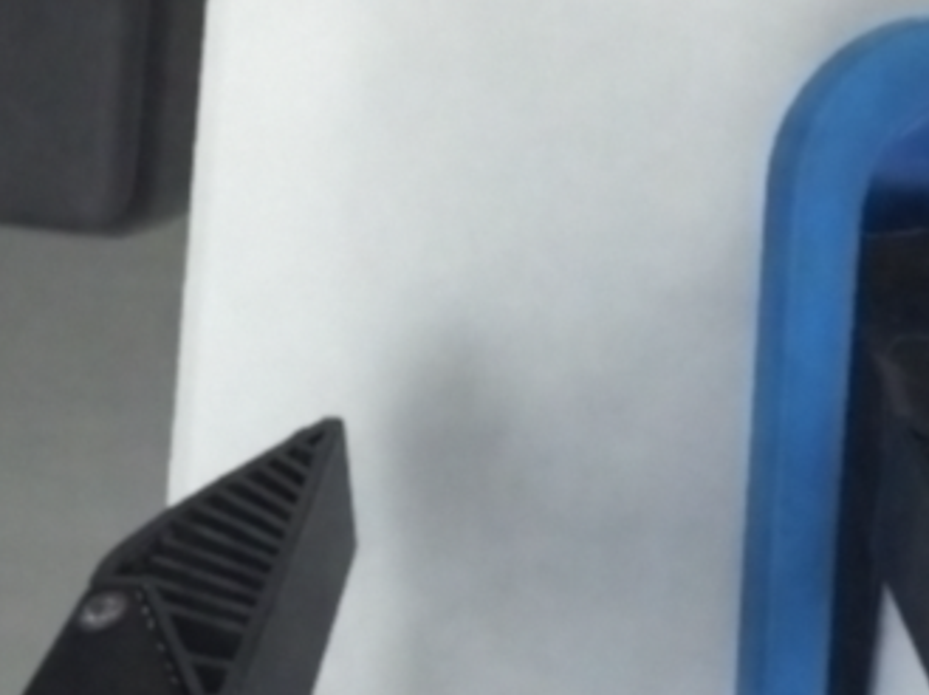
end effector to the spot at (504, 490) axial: 36 millimetres
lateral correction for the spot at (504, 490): left
